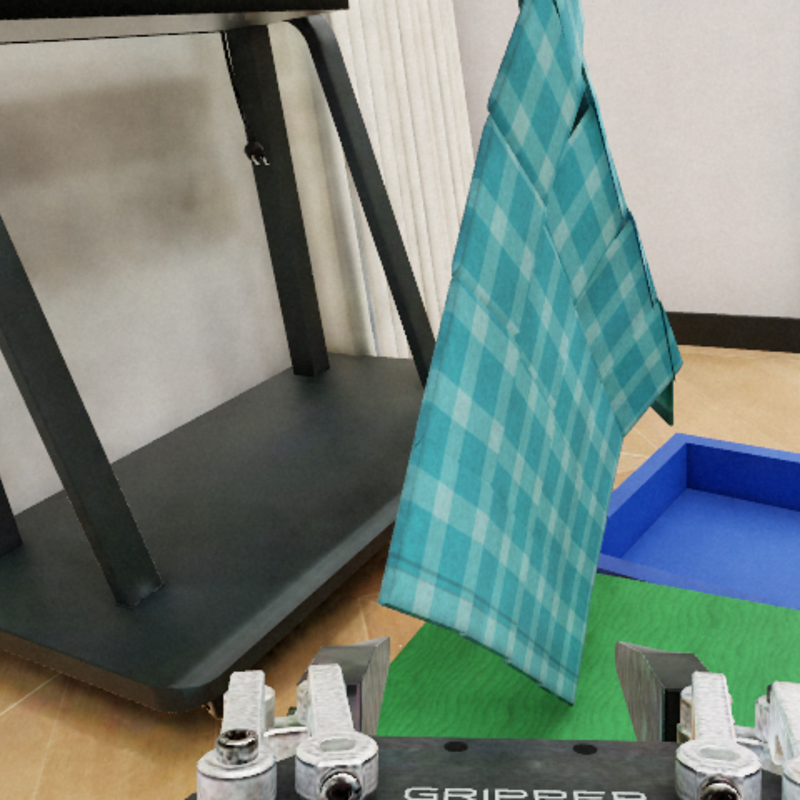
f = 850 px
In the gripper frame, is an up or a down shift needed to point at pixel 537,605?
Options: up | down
down

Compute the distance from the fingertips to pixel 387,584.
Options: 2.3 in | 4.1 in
4.1 in

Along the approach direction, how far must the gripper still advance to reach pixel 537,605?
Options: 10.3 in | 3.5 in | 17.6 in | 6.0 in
10.3 in

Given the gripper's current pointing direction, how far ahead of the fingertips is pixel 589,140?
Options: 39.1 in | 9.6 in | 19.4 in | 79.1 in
9.6 in

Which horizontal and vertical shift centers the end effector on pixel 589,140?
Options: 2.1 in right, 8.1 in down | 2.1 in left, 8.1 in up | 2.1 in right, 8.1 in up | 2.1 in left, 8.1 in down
2.1 in right, 8.1 in up

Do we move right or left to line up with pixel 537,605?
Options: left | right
right

